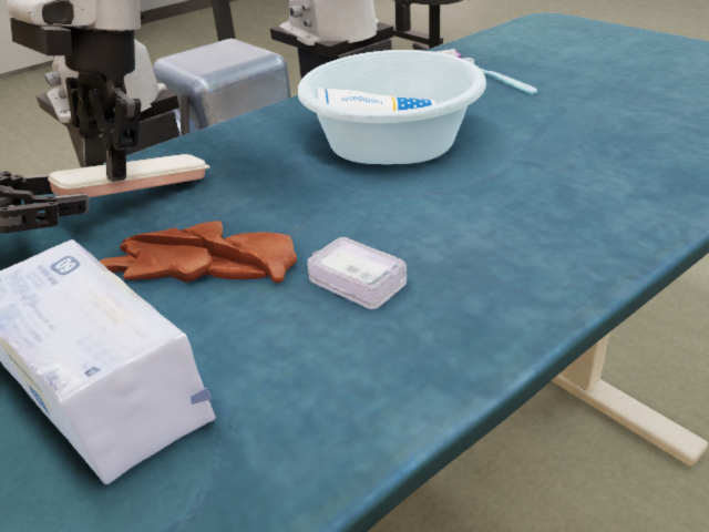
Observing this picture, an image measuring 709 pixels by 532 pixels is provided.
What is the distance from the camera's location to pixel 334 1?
4.193 ft

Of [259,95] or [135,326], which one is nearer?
[135,326]

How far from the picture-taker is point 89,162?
81.7 centimetres

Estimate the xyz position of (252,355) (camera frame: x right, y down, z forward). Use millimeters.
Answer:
(-94, 82, 606)

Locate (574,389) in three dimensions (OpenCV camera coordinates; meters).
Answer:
(0.523, 0.294, 1.574)

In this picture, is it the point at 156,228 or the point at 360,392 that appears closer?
the point at 360,392

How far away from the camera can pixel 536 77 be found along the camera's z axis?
1133 mm

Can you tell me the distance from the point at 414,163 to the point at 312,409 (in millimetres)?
451

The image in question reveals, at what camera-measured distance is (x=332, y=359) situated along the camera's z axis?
1.949 feet

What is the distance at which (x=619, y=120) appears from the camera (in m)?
0.968

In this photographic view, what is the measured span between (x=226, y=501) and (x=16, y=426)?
20.7 cm

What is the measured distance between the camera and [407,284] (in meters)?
0.678

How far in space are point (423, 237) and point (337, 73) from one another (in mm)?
369

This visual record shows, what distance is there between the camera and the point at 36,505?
488mm

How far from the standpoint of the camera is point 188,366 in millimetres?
508

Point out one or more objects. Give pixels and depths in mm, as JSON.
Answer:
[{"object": "toothbrush case", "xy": [132, 185], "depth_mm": 816}, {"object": "tissue pack", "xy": [75, 336], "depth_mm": 500}, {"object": "orange-brown cloth", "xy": [147, 263], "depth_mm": 716}, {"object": "clear small box", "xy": [360, 282], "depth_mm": 645}, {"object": "pale blue basin", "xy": [383, 144], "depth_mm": 864}]

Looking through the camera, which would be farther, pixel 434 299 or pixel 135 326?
pixel 434 299

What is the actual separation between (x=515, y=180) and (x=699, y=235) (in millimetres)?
224
